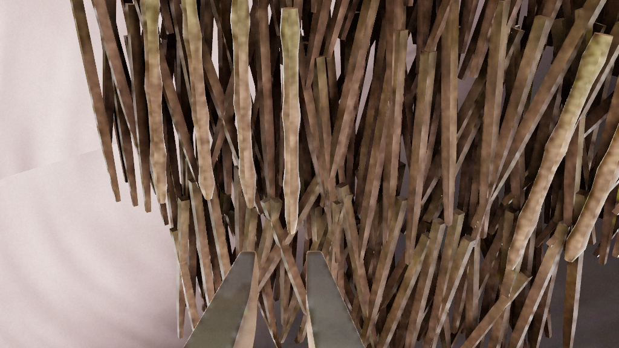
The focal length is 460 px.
1. For alignment with the spot at column 618, row 9, is a rightward move of the end effector required? Reply YES or NO.
YES
2. how far r the fingers from the cutting at column 291, row 92
Answer in cm. Round it.
That's about 6 centimetres.
3. What advance is still needed to bring the fingertips level with the spot at column 572, row 217? Answer in cm. Round it.
Something like 3 centimetres.
4. If I wanted my jaws lined up with the spot at column 433, row 16, how far would I slide sideways? Answer in cm. Round it.
5 centimetres right or so.
5. How far should you strafe to line up with the spot at column 572, row 217? Answer in cm. Round it.
10 centimetres right, approximately.
